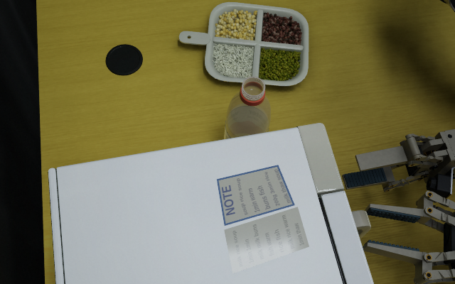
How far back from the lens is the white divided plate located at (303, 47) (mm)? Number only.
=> 881
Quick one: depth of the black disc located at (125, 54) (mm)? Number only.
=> 884
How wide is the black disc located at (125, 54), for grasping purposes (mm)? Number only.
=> 62
